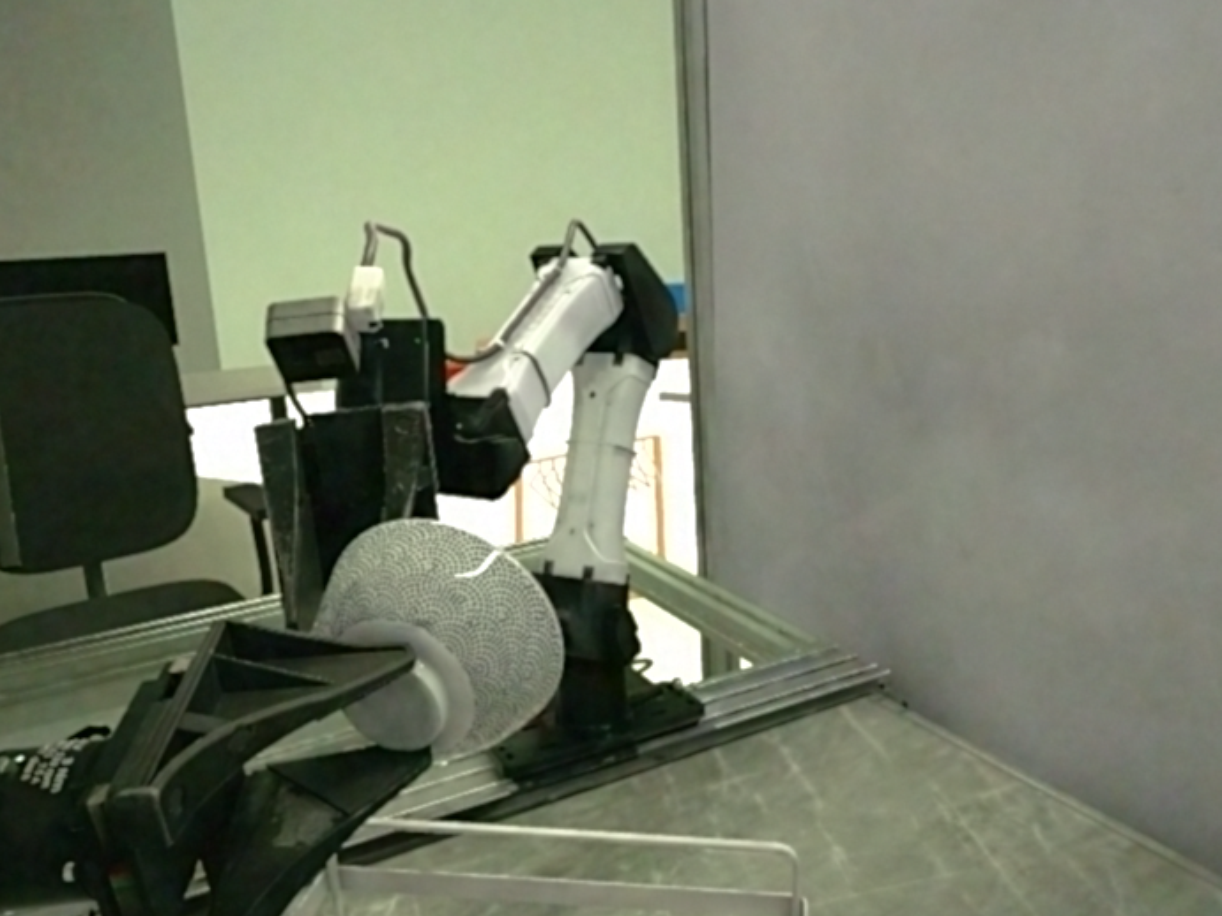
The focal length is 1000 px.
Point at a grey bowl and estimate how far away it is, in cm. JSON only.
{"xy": [480, 687], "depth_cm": 42.0}
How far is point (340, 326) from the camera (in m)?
0.516
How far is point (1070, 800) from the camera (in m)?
0.774
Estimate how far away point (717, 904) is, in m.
0.519
